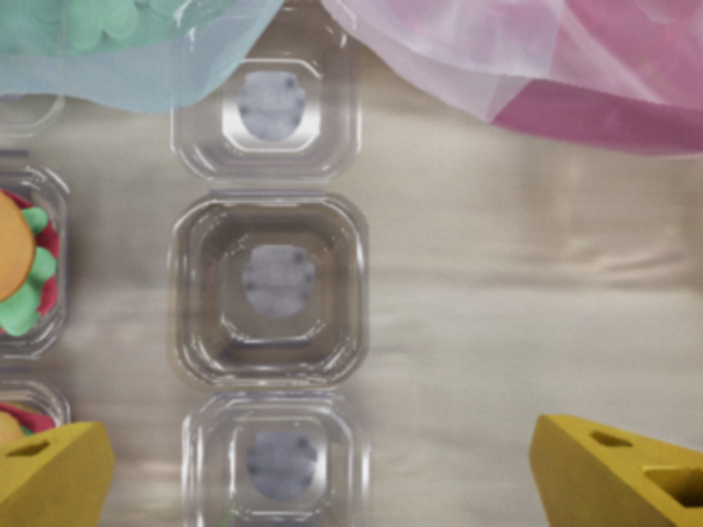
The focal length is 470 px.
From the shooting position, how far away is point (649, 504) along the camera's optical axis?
65 millimetres

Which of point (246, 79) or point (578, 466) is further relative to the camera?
point (246, 79)

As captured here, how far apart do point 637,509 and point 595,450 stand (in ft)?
0.040

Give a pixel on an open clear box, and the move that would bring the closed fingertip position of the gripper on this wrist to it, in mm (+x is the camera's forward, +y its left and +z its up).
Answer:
(305, 237), offset (117, 15, 47)

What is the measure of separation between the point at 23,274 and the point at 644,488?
20.4cm

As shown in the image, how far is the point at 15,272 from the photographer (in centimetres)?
17.7

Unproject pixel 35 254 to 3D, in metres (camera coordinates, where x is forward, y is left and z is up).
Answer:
(0.181, 0.126, 0.004)

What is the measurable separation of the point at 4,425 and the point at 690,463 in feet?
0.709

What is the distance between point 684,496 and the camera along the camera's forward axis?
77 millimetres

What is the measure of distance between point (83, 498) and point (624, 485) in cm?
9.1

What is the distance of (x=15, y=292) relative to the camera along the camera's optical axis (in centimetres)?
17.9

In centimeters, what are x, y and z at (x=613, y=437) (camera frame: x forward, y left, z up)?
(8.4, -4.6, -3.0)

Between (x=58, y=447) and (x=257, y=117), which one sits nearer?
(x=58, y=447)

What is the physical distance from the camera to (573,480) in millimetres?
84

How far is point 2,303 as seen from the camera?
0.602 ft

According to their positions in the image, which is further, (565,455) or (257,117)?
(257,117)

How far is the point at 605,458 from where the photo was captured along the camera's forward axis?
77mm

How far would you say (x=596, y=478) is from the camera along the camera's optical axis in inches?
3.04
